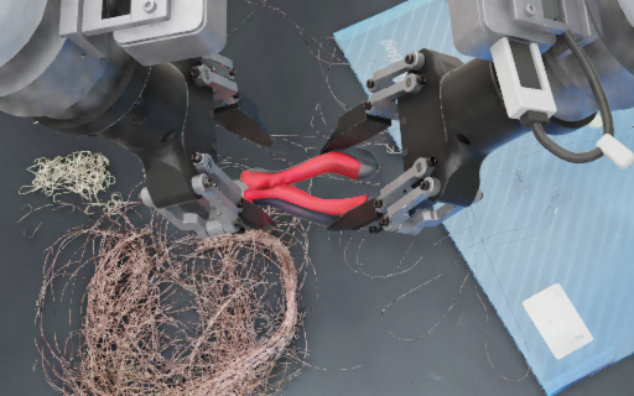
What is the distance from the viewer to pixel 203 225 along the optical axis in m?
0.624

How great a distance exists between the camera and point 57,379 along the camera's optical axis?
0.818 meters

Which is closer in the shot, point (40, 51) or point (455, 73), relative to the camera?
point (40, 51)

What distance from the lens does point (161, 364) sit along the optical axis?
0.817 metres

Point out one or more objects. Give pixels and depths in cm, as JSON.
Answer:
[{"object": "red handled pliers", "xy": [301, 204], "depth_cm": 70.9}]

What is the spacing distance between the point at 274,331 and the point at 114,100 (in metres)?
0.347

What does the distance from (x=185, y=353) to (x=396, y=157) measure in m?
0.222

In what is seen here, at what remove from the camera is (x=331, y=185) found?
87.1cm

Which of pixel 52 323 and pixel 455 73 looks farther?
pixel 52 323

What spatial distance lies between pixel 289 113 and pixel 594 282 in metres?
0.269

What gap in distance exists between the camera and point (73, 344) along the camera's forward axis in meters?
0.827

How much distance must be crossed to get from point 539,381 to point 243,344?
216 millimetres

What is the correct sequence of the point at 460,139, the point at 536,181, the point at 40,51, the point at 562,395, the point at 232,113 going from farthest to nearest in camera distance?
1. the point at 536,181
2. the point at 562,395
3. the point at 232,113
4. the point at 460,139
5. the point at 40,51

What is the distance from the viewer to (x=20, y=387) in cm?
81.6

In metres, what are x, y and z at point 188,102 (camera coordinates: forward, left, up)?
(0.599, 0.068, 0.051)

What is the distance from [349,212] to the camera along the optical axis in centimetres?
68.4

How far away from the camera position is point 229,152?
880 millimetres

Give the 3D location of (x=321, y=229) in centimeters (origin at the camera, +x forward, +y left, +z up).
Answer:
(85.9, -0.3, -2.4)
